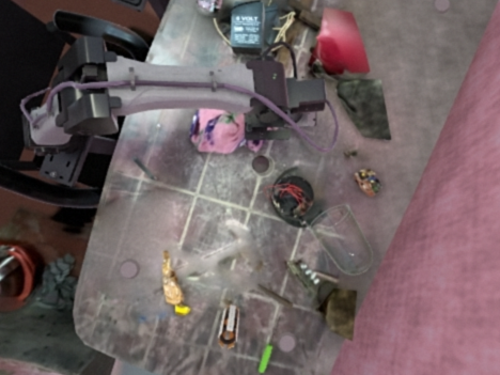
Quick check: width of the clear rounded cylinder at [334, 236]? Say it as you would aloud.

ninety-five millimetres

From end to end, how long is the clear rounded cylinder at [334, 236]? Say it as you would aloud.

one hundred sixty-four millimetres

